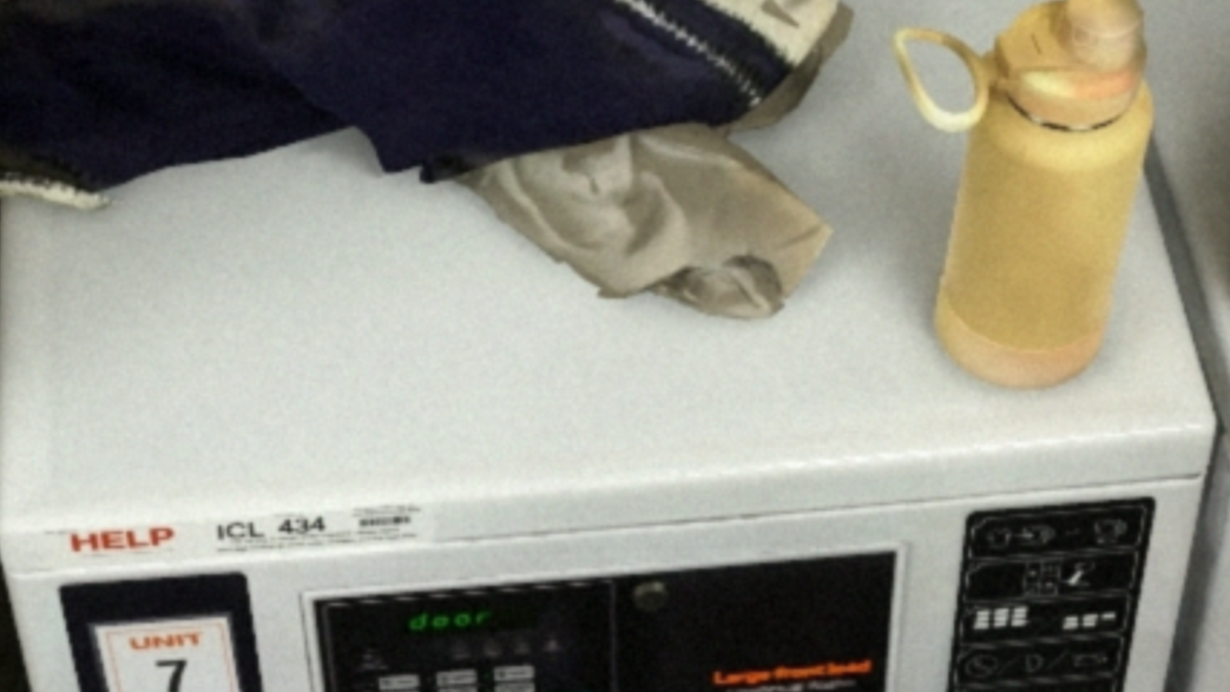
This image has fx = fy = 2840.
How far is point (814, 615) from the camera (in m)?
1.657
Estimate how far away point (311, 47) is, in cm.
162.1
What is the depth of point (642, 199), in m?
1.648
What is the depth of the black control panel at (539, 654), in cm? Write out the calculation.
True span ≈ 33.4 cm
Edge pixels: (322, 673), (887, 626)
Span in the image = √((887 − 322)² + (673 − 626)²) = 567 px
Distance = focal length × true span / span in the image = 2840 × 33.4 / 567 = 167.3 cm
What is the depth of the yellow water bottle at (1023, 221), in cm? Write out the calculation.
True span ≈ 9.1 cm
Edge pixels: (955, 206), (1123, 244)
Span in the image = √((1123 − 955)² + (244 − 206)²) = 172 px
Distance = focal length × true span / span in the image = 2840 × 9.1 / 172 = 150.3 cm
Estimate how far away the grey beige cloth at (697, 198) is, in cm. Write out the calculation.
True span ≈ 12.3 cm
Edge pixels: (665, 126), (752, 318)
Span in the image = √((752 − 665)² + (318 − 126)²) = 211 px
Distance = focal length × true span / span in the image = 2840 × 12.3 / 211 = 165.6 cm
